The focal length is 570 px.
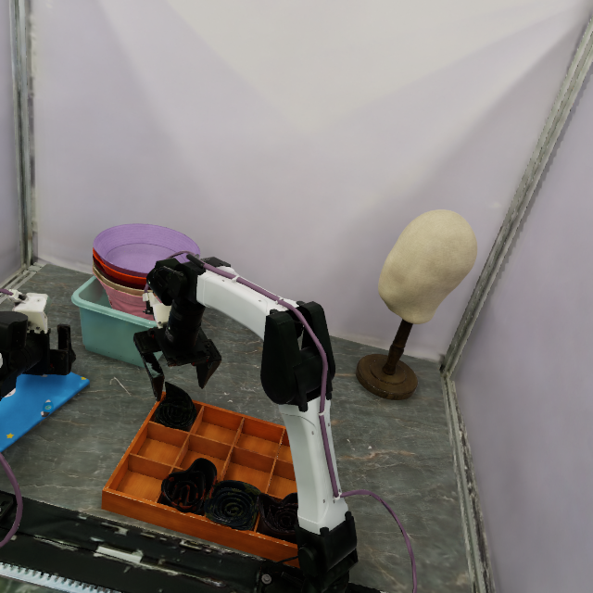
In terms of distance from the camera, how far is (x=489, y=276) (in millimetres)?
1424

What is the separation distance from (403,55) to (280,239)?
53.4cm

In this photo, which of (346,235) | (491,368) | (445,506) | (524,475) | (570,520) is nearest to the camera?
(570,520)

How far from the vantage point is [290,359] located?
768mm

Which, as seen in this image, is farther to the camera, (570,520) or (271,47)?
(271,47)

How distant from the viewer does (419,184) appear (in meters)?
1.374

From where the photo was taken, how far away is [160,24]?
49.96 inches

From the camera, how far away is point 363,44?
1.234 m

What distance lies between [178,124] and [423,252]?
2.203 ft

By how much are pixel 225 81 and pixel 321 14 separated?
260 millimetres

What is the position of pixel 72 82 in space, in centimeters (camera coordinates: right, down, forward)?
(-53.6, -51.4, 135.8)

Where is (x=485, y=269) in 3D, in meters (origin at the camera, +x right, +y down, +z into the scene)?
(0.473, -0.068, 1.420)

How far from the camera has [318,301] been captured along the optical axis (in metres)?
1.573

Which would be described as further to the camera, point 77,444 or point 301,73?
point 301,73

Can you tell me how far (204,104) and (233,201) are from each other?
248 millimetres

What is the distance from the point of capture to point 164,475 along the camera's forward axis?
102.4 cm

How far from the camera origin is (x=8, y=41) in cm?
128.9
